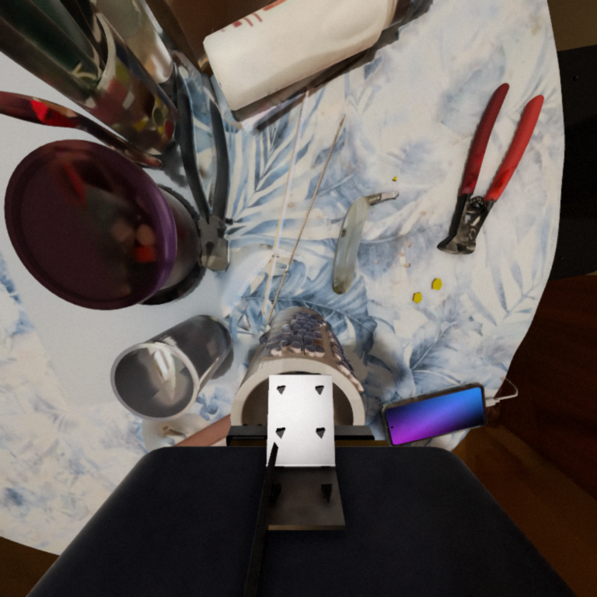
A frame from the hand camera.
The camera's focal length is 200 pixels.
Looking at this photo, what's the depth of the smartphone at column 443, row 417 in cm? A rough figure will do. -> 30 cm
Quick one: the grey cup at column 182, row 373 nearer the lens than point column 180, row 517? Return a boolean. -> false
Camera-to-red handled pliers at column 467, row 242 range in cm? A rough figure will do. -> 25 cm
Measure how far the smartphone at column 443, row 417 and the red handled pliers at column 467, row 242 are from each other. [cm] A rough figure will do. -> 26 cm
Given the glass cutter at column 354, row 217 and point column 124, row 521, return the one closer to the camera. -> point column 124, row 521
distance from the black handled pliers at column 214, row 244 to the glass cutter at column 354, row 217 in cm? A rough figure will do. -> 17 cm
